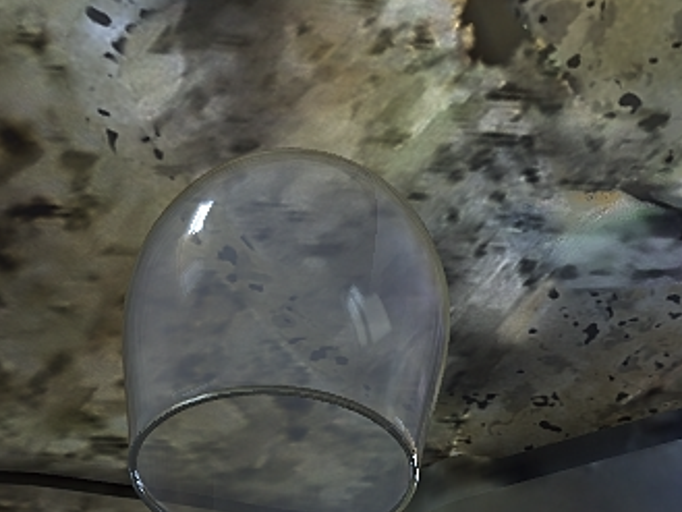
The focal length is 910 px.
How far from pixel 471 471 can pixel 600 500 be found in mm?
53

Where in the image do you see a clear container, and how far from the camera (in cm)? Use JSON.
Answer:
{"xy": [253, 285], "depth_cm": 20.5}

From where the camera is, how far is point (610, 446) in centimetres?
32.7

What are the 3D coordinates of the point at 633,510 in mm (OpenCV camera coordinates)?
(99, 86, 307)

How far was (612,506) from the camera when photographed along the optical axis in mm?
312

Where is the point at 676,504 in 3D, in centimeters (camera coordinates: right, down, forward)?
(11.2, 8.3, 30.1)

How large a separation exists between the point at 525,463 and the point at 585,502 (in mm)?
29

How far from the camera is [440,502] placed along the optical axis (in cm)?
34.9

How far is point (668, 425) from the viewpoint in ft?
1.054

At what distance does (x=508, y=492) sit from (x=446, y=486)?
0.026m

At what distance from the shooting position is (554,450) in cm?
33.7

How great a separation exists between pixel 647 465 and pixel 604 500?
20mm

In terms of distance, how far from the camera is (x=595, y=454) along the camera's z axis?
328 mm

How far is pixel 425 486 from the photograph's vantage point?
1.181 feet

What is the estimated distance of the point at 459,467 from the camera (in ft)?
1.161
